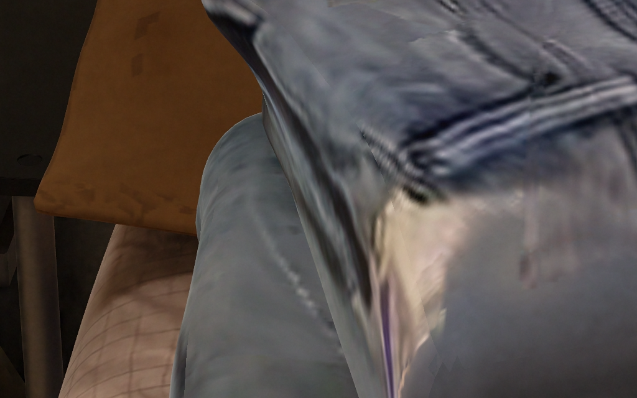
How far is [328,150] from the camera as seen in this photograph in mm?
620

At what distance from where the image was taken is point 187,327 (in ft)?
2.146

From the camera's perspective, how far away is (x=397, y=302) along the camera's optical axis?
54.5cm

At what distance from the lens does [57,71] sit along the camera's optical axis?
129.9 cm

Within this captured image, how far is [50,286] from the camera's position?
1242mm

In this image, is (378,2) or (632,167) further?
(378,2)

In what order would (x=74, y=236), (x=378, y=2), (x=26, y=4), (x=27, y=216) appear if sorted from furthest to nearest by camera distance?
(x=74, y=236), (x=26, y=4), (x=27, y=216), (x=378, y=2)

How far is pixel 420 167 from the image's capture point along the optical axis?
575mm

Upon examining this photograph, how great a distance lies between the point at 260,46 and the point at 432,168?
123mm

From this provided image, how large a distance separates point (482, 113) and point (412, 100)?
0.074 feet

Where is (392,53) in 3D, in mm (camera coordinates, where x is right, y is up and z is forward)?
(19, 38, 636)

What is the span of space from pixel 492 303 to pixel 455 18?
0.148m

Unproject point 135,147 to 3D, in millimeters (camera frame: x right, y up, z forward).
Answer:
(-70, 20, 936)

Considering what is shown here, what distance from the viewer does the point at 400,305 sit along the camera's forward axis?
54.3cm

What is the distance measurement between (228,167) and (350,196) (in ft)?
0.469

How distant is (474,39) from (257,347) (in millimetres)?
97

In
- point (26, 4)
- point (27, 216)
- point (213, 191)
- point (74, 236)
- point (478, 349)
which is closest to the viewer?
point (478, 349)

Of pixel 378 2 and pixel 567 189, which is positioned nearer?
pixel 567 189

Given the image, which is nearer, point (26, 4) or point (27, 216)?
point (27, 216)

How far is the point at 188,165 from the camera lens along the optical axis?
3.039ft

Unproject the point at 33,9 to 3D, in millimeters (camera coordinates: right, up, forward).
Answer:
(-159, 106, 1367)

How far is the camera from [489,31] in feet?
2.100

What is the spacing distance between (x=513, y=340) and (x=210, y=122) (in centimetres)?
45.1
